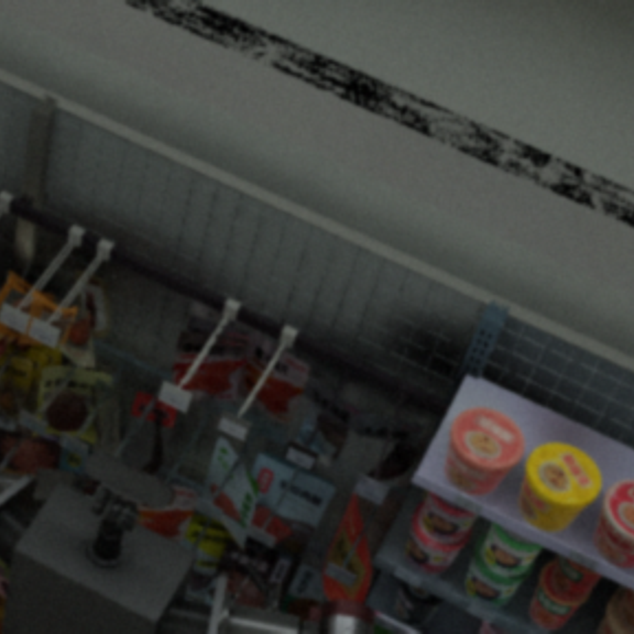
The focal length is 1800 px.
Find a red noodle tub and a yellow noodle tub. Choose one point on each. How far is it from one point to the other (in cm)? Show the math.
Red noodle tub: pixel (626, 520), depth ~ 310.8 cm
Yellow noodle tub: pixel (560, 489), depth ~ 313.2 cm
Gap in the image plane ~ 12.0 cm
Depth gap = 313.2 - 310.8 = 2.4 cm
Total distance = sqrt(gap in the image plane**2 + depth gap**2) = sqrt(12.0**2 + 2.4**2) = 12.2 cm
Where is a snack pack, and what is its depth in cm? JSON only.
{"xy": [80, 340], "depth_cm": 364.4}
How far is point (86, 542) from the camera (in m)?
3.063
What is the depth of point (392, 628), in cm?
357.1
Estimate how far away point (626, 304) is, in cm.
335.8
